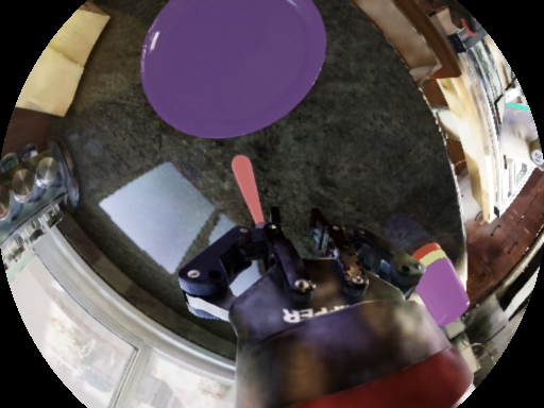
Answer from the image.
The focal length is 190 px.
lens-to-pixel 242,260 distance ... 124 mm.
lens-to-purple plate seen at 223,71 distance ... 150 mm.
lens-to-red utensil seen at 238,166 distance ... 192 mm.
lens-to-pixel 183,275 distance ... 74 mm.
